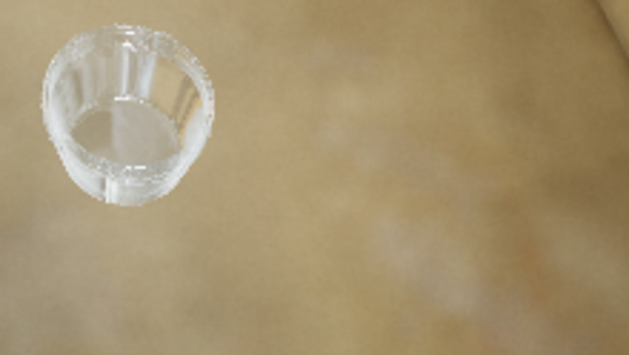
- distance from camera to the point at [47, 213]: 49.2 cm
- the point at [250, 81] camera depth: 55.8 cm
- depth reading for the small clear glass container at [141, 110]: 52.6 cm
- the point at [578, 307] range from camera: 54.5 cm
